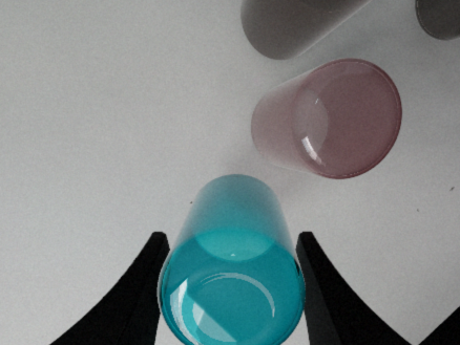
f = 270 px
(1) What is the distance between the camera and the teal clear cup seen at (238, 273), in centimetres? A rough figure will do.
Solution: 10 cm
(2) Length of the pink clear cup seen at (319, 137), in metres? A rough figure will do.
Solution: 0.10 m
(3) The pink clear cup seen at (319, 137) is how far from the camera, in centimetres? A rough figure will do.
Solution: 14 cm
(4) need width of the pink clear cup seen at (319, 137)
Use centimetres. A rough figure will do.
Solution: 6 cm
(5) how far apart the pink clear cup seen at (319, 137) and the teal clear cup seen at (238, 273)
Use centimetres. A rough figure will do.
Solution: 8 cm
